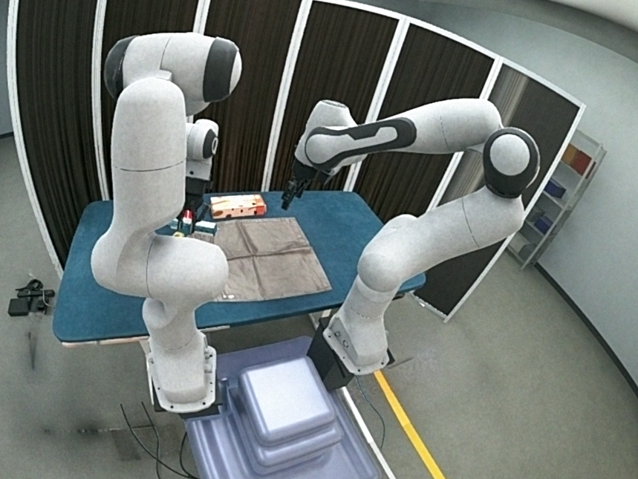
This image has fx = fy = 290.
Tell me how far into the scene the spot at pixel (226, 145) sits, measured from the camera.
64.0 inches.
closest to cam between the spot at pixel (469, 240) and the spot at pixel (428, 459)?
The spot at pixel (469, 240).
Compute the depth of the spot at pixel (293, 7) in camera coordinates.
49.0 inches.
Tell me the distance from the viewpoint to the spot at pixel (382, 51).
50.8 inches.
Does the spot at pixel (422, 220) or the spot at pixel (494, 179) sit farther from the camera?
The spot at pixel (422, 220).
